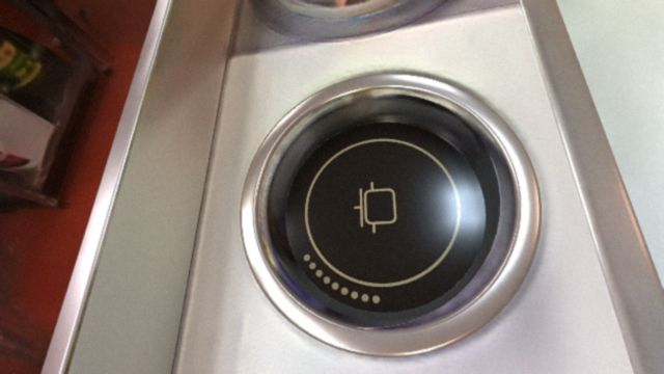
Tell me how far into the scene the spot at pixel [329, 246] sits, measured from the camera.
=> 279 millimetres
Give me the depth of the spot at pixel [167, 5].
=> 259 millimetres
Is the spot at pixel [103, 236] at less than 400 millimetres from the camera? Return a boolean.
=> True
How far does the camera sit from the black burner at [388, 216]?
=> 277 millimetres
Check whether the distance from the camera to the spot at pixel [508, 297] exceeds 100 millimetres. Return a boolean.
=> True
please estimate depth for the spot at pixel [90, 221]
=> 192 millimetres
Please report the distance between the lens and the spot at pixel [454, 320].
=> 198 millimetres
The black burner at [388, 216] and the spot at pixel [90, 221]: distance?
=> 222 millimetres
